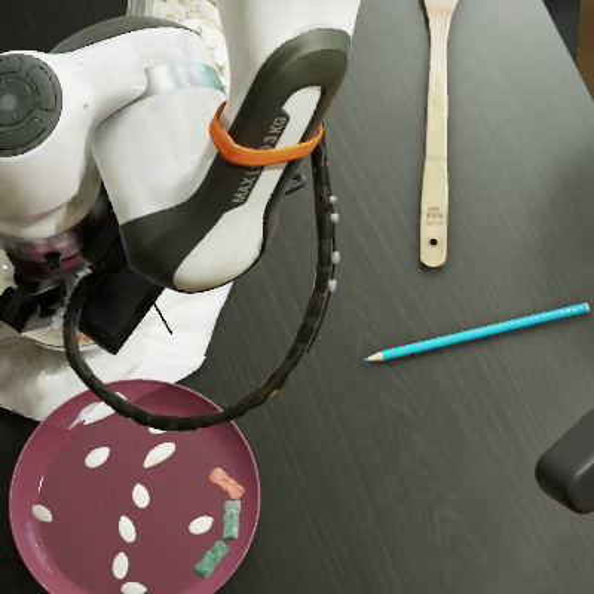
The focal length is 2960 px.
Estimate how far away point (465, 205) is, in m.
2.285
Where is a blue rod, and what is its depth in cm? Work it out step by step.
Pixel: (542, 318)
Edge pixels: (363, 360), (587, 307)
Size in pixels = sqrt((587 - 363)^2 + (360 - 307)^2) = 230 px
Physical size: about 17.5 cm
Depth = focal length * physical size / size in pixels = 2960 * 17.5 / 230 = 225.2 cm
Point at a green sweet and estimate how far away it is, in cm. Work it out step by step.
Pixel: (216, 553)
Edge pixels: (198, 574), (225, 543)
Size in pixels = sqrt((225 - 198)^2 + (574 - 543)^2) = 41 px
Physical size: about 3.0 cm
Depth = focal length * physical size / size in pixels = 2960 * 3.0 / 41 = 216.6 cm
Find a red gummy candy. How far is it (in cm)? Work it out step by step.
Pixel: (220, 478)
Edge pixels: (211, 472), (240, 496)
Size in pixels = sqrt((240 - 211)^2 + (496 - 472)^2) = 38 px
Physical size: about 2.9 cm
Depth = focal length * physical size / size in pixels = 2960 * 2.9 / 38 = 225.9 cm
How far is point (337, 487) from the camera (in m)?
2.212
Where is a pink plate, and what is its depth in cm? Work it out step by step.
Pixel: (82, 562)
Edge pixels: (8, 491), (259, 491)
Size in pixels = 259 - 8 = 251 px
Physical size: about 18.6 cm
Depth = focal length * physical size / size in pixels = 2960 * 18.6 / 251 = 219.3 cm
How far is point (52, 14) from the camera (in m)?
2.340
